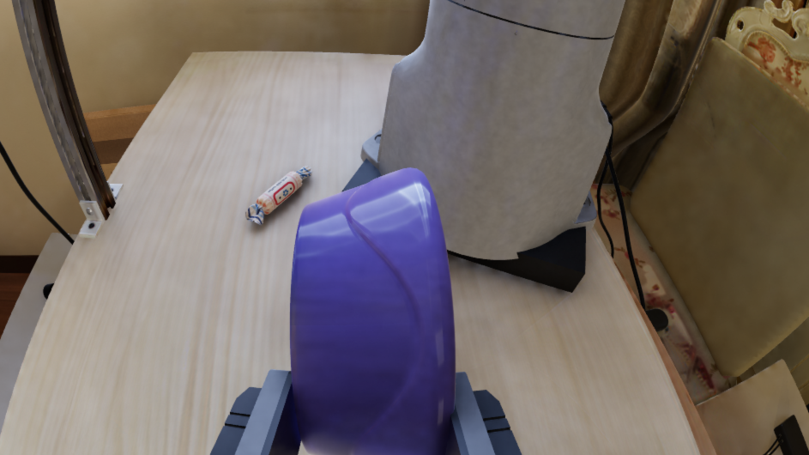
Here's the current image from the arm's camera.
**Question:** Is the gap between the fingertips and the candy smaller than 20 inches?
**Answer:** yes

